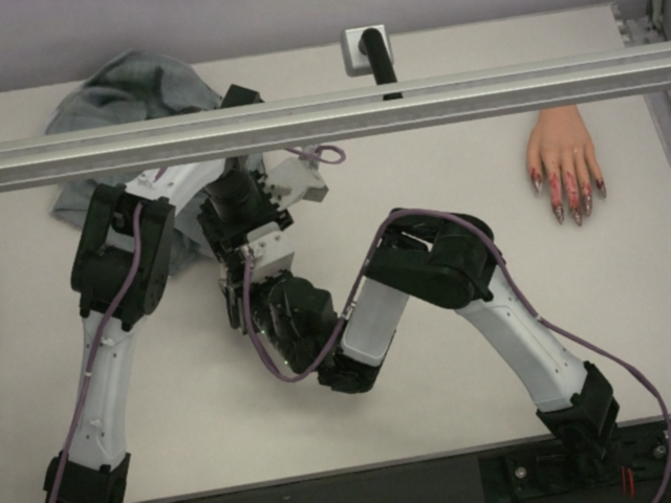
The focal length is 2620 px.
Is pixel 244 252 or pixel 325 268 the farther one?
pixel 325 268

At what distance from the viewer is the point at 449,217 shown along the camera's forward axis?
9.456ft

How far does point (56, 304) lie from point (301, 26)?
1.894 feet

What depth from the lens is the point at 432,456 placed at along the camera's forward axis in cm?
318.8

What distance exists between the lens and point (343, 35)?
2289 millimetres

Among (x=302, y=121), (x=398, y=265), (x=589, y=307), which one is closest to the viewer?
(x=302, y=121)

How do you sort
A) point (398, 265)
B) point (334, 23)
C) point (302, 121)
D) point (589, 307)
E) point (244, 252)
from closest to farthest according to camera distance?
point (302, 121) < point (398, 265) < point (244, 252) < point (589, 307) < point (334, 23)

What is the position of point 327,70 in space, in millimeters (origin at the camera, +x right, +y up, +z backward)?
(-11, 248, -3604)

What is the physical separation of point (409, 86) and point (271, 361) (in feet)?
3.266

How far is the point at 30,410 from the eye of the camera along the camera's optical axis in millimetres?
3227

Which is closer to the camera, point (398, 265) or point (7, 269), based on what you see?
point (398, 265)

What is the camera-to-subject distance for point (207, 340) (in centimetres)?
329.8

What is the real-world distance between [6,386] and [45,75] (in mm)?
550

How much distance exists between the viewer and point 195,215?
3347 mm

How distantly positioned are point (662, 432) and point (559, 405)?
8.19 inches

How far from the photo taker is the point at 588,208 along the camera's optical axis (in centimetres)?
341.8

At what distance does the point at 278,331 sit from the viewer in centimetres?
311.9

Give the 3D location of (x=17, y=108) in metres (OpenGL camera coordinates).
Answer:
(-0.432, 0.194, -3.561)

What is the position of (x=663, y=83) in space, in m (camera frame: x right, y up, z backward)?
(0.277, 0.142, -2.217)

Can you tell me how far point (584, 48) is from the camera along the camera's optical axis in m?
3.630

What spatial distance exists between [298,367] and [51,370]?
33.0cm

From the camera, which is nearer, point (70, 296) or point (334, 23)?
point (70, 296)

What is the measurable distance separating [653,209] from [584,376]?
0.457m
